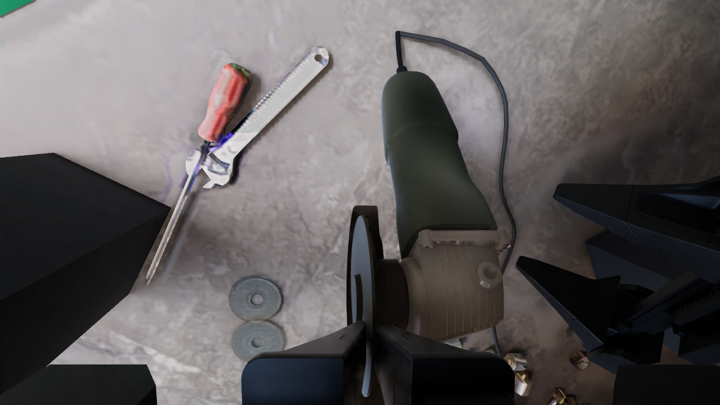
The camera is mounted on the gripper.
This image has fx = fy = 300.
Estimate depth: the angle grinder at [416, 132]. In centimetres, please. Somewhere near 24.0 centimetres.
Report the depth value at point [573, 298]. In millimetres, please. I'd estimate 225 millimetres.
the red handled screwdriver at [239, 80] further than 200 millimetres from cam Yes.
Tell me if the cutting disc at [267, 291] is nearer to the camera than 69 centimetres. Yes.
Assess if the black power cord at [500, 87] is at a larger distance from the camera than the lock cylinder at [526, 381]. No.
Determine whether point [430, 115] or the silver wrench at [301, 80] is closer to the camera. Point [430, 115], by the look of it.
